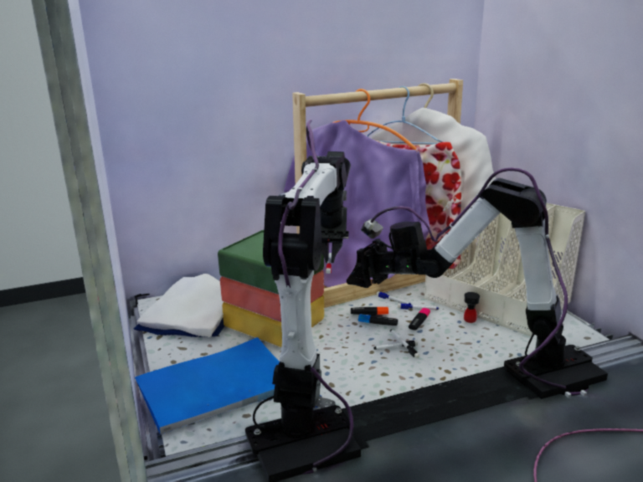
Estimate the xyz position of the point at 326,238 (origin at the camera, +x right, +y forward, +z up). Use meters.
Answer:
(0.010, 1.318, 0.007)

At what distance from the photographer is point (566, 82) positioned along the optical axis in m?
1.581

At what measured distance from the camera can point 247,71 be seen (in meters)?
1.666

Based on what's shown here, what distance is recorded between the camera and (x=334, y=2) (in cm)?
168.7

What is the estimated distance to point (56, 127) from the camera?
56.5 cm

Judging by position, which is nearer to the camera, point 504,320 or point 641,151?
point 641,151

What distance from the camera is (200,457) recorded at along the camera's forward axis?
1125 mm

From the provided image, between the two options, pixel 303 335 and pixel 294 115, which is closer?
pixel 303 335

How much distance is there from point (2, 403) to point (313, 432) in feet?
6.552

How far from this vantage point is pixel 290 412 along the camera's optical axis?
1.115m

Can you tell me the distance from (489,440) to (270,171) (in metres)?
1.002

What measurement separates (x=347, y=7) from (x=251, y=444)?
4.037 ft

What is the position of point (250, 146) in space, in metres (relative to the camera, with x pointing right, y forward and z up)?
(-0.209, 1.743, 0.278)

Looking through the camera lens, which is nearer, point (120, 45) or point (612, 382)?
point (612, 382)

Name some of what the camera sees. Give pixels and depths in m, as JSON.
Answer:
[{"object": "dark blue folded cloth", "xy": [137, 327], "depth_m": 1.575}, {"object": "blue folder", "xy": [184, 383], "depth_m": 1.321}, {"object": "wooden clothes rack", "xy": [300, 153], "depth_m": 1.592}, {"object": "orange hanger", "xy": [395, 133], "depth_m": 1.619}, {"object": "white folded cloth", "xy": [182, 299], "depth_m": 1.627}]

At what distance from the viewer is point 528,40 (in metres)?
1.692

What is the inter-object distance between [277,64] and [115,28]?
44.0 centimetres

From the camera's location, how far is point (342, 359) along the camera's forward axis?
1429 mm
